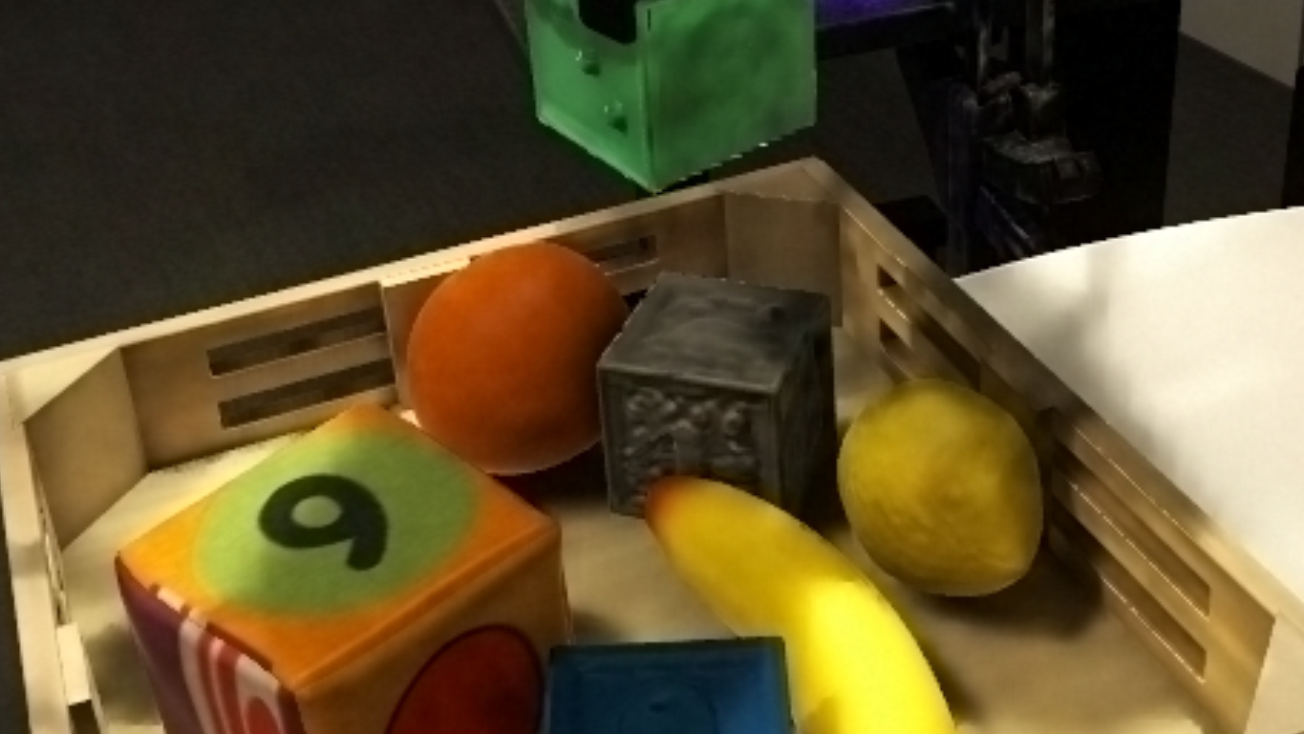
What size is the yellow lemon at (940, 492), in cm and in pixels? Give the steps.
Physical size ~ 5.7 cm
Edges: (940, 379), (940, 592)
Size in pixels = 592 - 379 = 213 px
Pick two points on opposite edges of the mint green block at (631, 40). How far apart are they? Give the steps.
Physical size ~ 7.5 cm
Edges: (530, 52), (813, 21)
Size in pixels = sqrt((813 - 530)**2 + (52 - 21)**2) = 285 px
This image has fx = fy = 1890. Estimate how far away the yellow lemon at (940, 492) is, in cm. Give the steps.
Depth = focal length * physical size / size in pixels = 1890 * 5.7 / 213 = 50.6 cm
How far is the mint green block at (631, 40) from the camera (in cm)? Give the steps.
Depth = focal length * physical size / size in pixels = 1890 * 7.5 / 285 = 49.7 cm
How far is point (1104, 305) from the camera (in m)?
0.653
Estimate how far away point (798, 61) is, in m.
0.484
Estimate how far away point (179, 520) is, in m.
0.449
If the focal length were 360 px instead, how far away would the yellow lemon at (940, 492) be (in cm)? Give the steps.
Depth = focal length * physical size / size in pixels = 360 * 5.7 / 213 = 9.6 cm
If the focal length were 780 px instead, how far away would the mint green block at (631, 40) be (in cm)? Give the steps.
Depth = focal length * physical size / size in pixels = 780 * 7.5 / 285 = 20.5 cm
